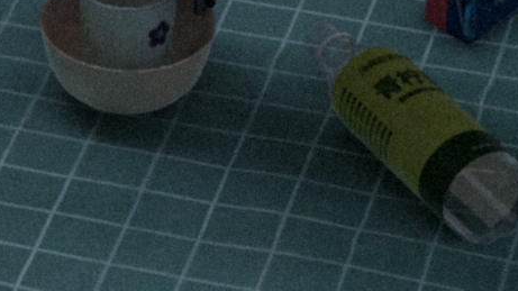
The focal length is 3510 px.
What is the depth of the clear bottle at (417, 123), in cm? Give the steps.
Real size ≈ 6.0 cm
Opposite edges: (382, 161), (447, 93)
Size in the image = sqrt((447 - 382)^2 + (161 - 93)^2) = 94 px
Distance from the camera = focal length * real size / size in the image = 3510 * 6.0 / 94 = 224.0 cm
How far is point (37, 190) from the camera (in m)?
2.248
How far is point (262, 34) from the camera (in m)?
2.396
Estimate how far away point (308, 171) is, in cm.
225.7
